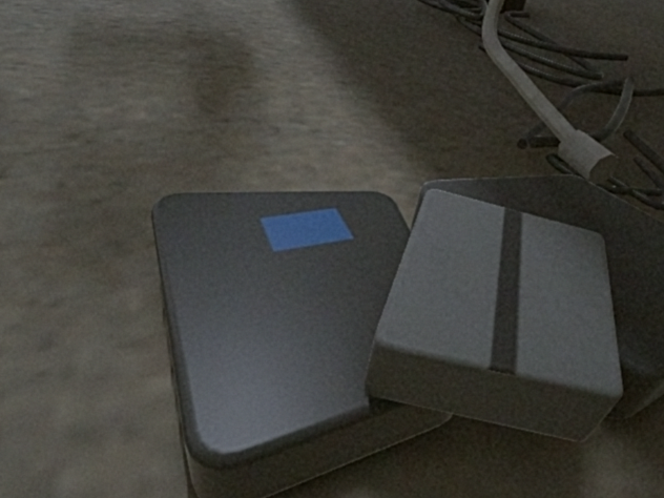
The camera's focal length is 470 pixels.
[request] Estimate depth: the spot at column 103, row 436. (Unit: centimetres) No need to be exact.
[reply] 16 cm from the camera.
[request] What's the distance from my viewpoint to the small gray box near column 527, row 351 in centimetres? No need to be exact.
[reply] Somewhere near 13 cm.
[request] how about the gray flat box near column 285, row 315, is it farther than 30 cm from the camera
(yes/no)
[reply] No
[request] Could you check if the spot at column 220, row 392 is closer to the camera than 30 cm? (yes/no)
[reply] Yes
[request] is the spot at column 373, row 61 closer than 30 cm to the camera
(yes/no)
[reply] No
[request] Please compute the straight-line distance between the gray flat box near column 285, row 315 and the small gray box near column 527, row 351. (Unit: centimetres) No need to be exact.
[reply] Estimated: 8 cm.
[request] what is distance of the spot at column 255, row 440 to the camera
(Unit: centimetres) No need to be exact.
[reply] Its depth is about 13 cm.
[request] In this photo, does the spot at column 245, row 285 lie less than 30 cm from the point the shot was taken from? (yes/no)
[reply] Yes
